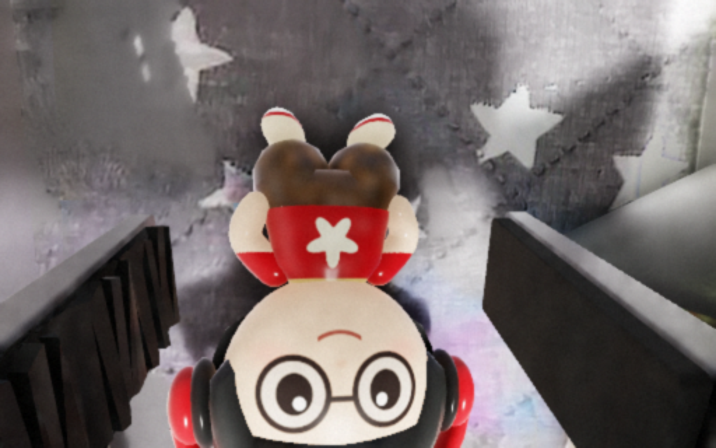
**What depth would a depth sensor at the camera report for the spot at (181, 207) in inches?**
Approx. 5.1 inches.

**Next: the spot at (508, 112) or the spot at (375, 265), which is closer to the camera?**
The spot at (375, 265).

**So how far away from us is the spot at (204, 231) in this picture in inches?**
Approx. 5.1 inches.

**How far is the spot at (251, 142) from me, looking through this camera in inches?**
Approx. 5.1 inches.

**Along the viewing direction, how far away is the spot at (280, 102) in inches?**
Approx. 5.0 inches.

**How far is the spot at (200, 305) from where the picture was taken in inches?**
Approx. 5.2 inches.

